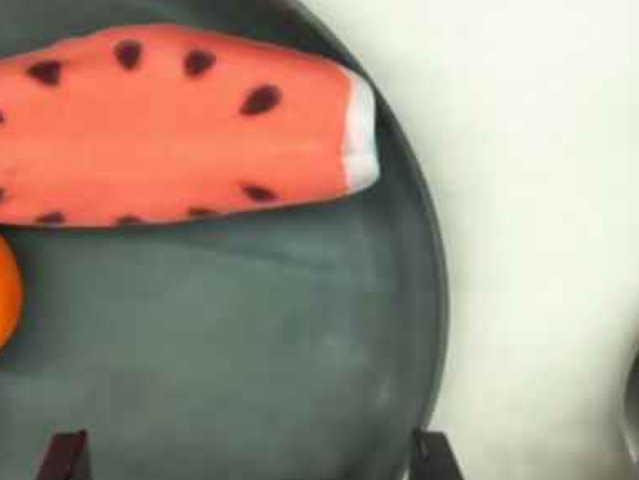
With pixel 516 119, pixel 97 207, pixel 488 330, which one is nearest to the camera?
pixel 97 207

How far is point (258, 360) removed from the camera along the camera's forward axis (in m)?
0.30

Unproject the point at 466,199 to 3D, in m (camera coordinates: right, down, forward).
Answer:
(0.047, -0.013, 0.291)

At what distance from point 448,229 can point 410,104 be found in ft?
0.14

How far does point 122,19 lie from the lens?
10.30 inches

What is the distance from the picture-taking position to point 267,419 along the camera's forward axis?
1.011 ft

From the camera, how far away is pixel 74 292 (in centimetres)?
29.0

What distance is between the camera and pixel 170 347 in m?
0.30

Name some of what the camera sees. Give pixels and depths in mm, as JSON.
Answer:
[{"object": "watermelon slice", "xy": [148, 114], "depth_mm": 226}]

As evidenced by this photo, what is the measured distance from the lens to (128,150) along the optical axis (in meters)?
0.22

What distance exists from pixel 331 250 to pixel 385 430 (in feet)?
0.21

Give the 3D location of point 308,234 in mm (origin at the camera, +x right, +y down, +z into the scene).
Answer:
(-4, -2, 286)

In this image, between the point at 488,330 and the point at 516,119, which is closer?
the point at 516,119

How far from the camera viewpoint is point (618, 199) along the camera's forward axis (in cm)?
29.3

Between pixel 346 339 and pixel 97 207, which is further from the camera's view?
pixel 346 339

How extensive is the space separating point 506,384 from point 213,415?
0.344 ft

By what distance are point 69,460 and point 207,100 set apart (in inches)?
4.03

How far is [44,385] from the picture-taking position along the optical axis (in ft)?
0.99
